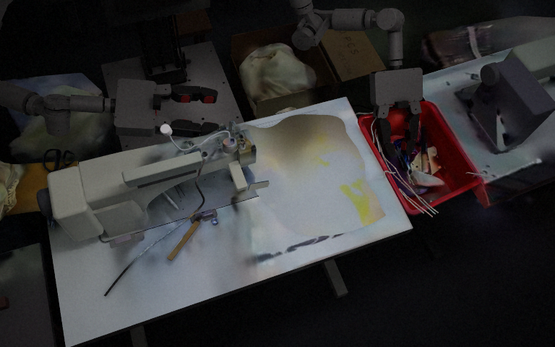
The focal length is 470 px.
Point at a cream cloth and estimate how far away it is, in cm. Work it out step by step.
Pixel: (307, 160)
Endpoints: (257, 194), (359, 153)
Size in pixels = √((359 − 257)² + (194 − 153)²) = 110 px
Actual size ≈ 37.4 cm
Depth = focal length × actual size / size in pixels = 470 × 37.4 / 110 = 159.8 cm
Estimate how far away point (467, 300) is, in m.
2.12
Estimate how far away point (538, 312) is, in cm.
211.7
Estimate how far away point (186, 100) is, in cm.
145.3
